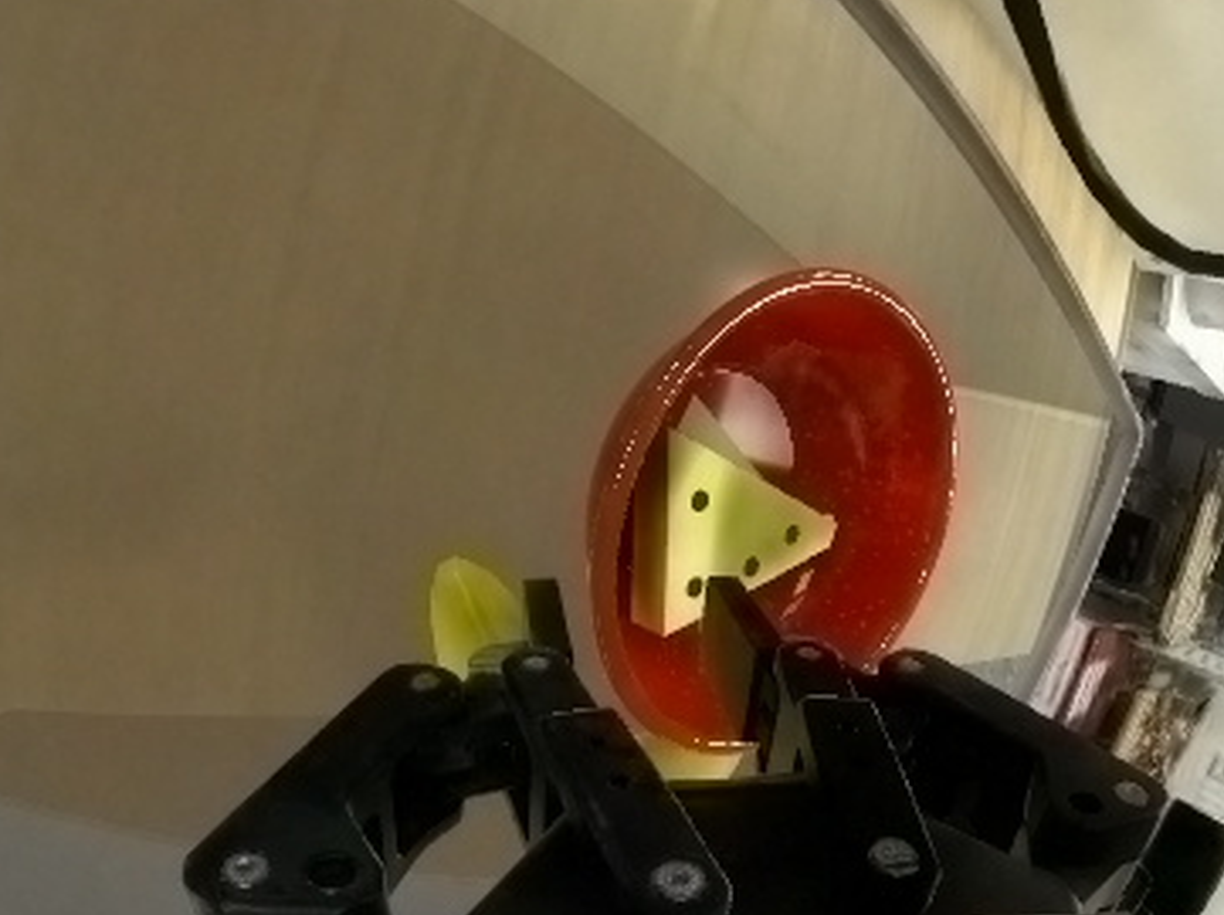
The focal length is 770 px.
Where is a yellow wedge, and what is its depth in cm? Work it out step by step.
Location: (676, 540)
Opposite edges: (659, 633), (750, 474)
Apparent span = sqrt((750 - 659)^2 + (633 - 474)^2) = 183 px
Actual span: about 6.0 cm
Depth = focal length * actual span / apparent span = 770 * 6.0 / 183 = 25.2 cm
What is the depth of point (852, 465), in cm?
28.1
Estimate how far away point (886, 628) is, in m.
0.27
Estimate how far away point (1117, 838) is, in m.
0.08
